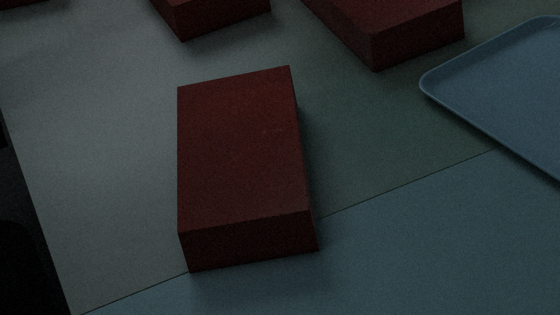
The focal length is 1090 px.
depth of the spot at 16,92
(Unit: millimeters) 1285 mm.
Okay, the spot at 384,110 versus the spot at 23,181: which one's closer to the camera? The spot at 384,110.
Can you tell how far the spot at 321,217 is from the camera (millimeters)? 1019 mm.
am i right that the spot at 374,202 is further from camera than the spot at 417,74
Yes or no? No.
